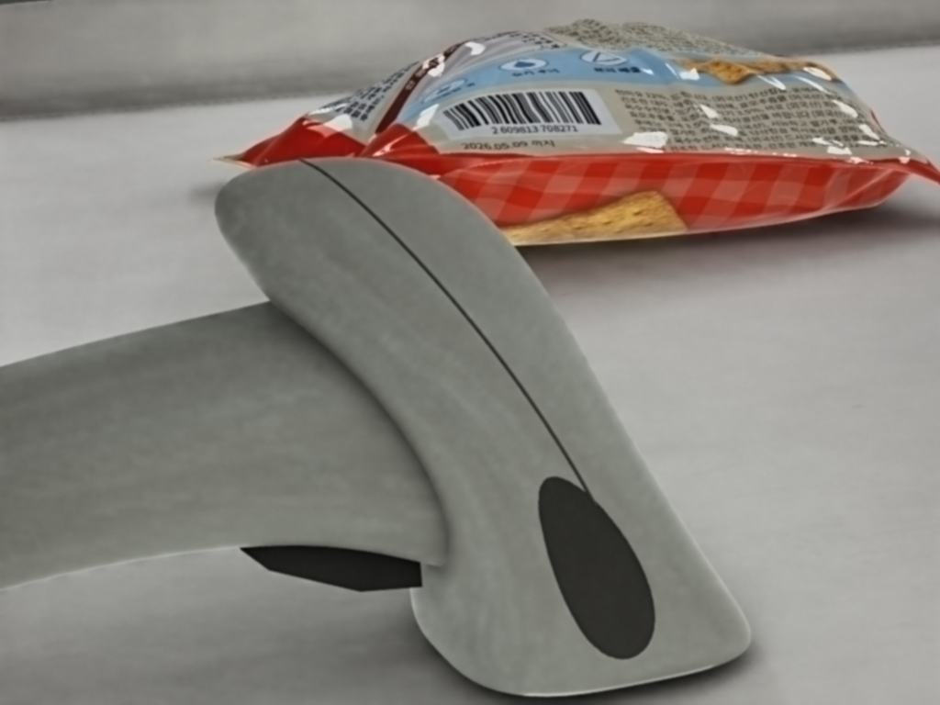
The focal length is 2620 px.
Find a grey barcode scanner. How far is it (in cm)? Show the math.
Pixel: (394, 366)
Opposite edges: (357, 591), (440, 181)
Apparent size = √((440 − 357)² + (591 − 181)²) = 418 px
Actual size ≈ 6.5 cm
Depth = focal length × actual size / apparent size = 2620 × 6.5 / 418 = 40.7 cm
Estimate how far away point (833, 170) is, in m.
0.699
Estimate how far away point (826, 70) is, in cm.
74.9
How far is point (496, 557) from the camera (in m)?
0.387
